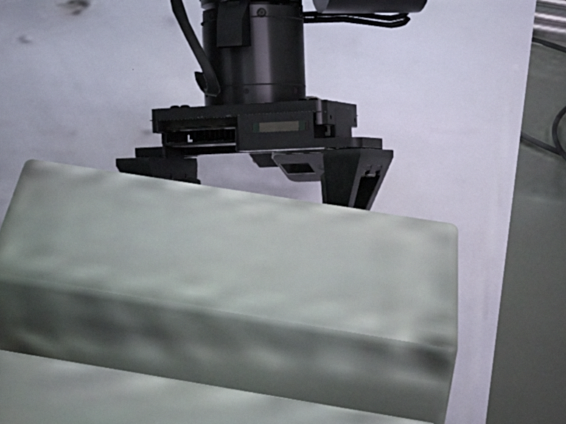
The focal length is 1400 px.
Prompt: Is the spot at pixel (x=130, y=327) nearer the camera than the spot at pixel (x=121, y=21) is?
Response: yes

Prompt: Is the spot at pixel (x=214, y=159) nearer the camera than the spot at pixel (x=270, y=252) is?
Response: no

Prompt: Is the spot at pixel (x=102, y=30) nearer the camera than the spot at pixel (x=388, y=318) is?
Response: no

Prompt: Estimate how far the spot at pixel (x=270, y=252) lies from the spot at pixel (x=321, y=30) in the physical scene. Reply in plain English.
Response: 16.0 inches

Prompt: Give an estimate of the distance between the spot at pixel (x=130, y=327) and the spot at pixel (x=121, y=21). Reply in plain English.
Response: That's roughly 17.0 inches.

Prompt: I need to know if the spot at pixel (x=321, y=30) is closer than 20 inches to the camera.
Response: no

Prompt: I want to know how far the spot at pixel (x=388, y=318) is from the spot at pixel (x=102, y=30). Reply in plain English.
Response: Best guess: 18.5 inches.

